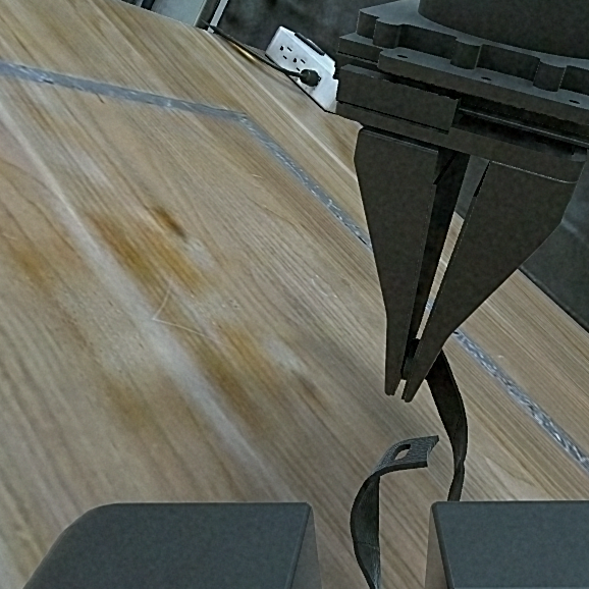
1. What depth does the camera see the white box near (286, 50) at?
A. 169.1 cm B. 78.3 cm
B
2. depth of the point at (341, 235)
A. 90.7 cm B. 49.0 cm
B
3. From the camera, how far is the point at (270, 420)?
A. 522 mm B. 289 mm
B
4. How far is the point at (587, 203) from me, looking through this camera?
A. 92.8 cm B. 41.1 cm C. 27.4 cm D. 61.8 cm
D
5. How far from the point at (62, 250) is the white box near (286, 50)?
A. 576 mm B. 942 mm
A
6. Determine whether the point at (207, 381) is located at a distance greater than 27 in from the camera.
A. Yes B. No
B
